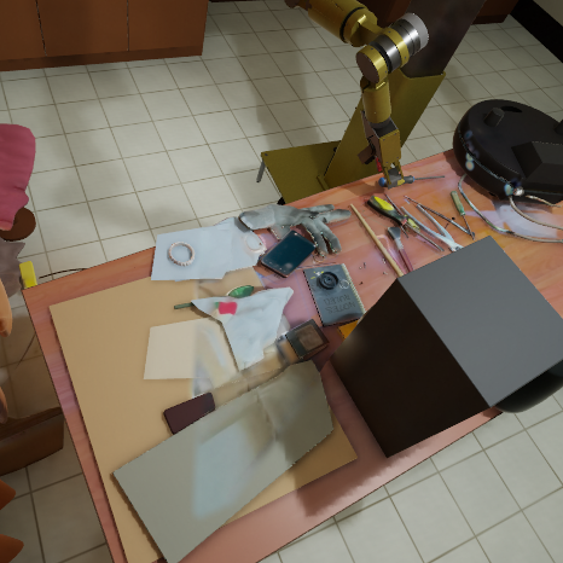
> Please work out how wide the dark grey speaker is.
19.4 centimeters.
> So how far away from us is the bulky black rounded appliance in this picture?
117.3 centimeters.
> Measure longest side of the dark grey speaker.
32.9 centimeters.
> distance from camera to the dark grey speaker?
63.6 centimeters.
